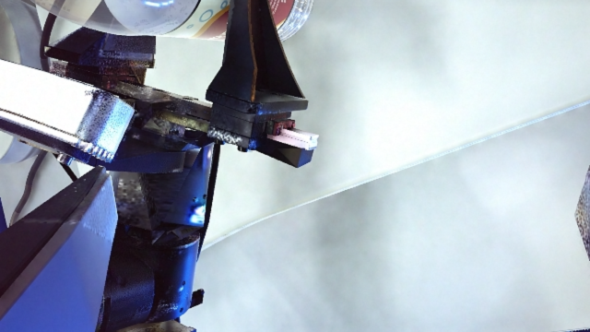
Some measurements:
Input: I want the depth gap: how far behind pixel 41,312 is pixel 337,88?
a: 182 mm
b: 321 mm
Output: b: 321 mm
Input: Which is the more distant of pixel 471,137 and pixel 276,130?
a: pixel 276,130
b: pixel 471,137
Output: b: pixel 471,137
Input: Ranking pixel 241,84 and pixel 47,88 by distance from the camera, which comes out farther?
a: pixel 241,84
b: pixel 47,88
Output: a: pixel 241,84
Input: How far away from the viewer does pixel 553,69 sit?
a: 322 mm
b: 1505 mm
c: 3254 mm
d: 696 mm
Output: a: 322 mm
